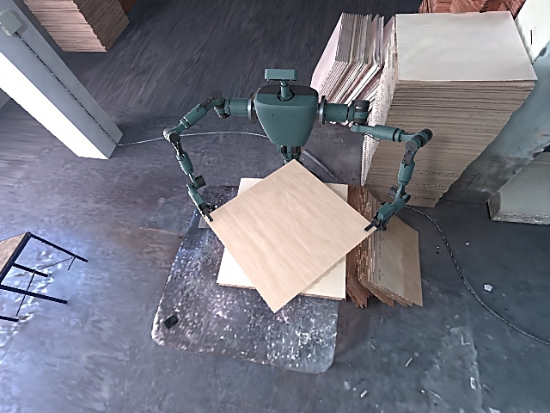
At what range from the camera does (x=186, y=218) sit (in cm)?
266.2

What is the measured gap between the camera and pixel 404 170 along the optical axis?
1.302 meters

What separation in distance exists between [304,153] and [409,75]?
1507 millimetres

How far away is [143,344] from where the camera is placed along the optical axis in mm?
2155

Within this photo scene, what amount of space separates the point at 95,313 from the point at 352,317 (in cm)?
207.9

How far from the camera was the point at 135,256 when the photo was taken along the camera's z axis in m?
2.525

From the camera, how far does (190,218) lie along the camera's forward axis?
2656 mm

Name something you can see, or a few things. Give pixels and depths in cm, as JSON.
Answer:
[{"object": "stool", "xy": [7, 252], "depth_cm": 192.7}, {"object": "leaning brown panel", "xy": [400, 265], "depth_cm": 203.5}]

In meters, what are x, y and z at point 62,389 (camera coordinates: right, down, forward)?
(-1.575, 1.352, 2.068)

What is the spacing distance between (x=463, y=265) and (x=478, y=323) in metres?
0.421

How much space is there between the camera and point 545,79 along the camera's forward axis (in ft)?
4.630

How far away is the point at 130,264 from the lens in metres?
2.494

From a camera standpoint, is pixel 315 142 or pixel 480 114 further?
pixel 315 142

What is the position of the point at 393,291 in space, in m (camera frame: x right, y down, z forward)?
(0.797, 0.571, 1.882)

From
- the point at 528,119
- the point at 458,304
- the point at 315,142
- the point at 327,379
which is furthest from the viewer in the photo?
the point at 315,142

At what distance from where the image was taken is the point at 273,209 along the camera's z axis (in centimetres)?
145.1

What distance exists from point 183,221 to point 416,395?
7.375ft

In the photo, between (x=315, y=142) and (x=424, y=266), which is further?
(x=315, y=142)
